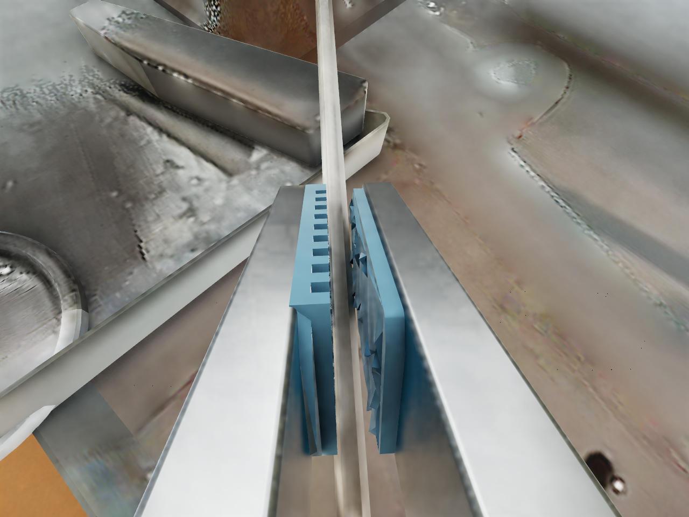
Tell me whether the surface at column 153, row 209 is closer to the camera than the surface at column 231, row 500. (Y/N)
N.
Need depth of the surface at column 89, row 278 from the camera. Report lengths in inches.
5.2
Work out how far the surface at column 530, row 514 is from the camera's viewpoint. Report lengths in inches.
0.7
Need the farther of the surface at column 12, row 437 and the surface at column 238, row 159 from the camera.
surface at column 238, row 159
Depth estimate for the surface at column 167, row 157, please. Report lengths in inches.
6.4
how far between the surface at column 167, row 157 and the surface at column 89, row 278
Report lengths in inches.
2.4
